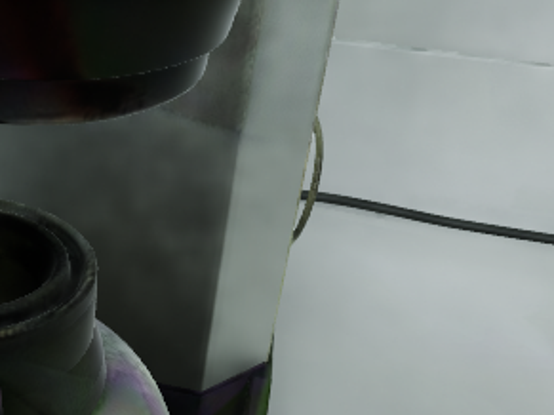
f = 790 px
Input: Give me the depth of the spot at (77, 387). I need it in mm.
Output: 258
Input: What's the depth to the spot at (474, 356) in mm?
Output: 585
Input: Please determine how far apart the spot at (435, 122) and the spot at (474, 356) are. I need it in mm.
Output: 223
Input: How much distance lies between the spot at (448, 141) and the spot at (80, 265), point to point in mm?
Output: 513
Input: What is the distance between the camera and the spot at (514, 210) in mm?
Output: 762
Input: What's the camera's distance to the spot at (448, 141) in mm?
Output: 732
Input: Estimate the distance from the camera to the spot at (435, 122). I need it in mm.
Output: 724
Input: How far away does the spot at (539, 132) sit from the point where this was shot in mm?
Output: 728
